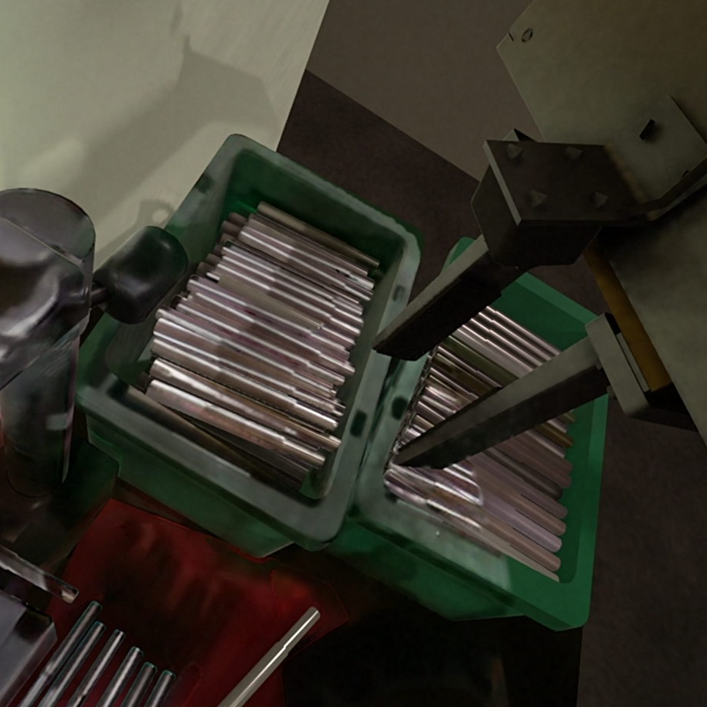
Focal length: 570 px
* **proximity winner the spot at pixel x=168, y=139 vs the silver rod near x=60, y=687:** the silver rod near x=60, y=687
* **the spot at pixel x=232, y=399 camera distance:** 0.366 meters
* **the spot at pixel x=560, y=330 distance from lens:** 0.571 meters
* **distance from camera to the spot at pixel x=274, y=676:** 0.414 meters
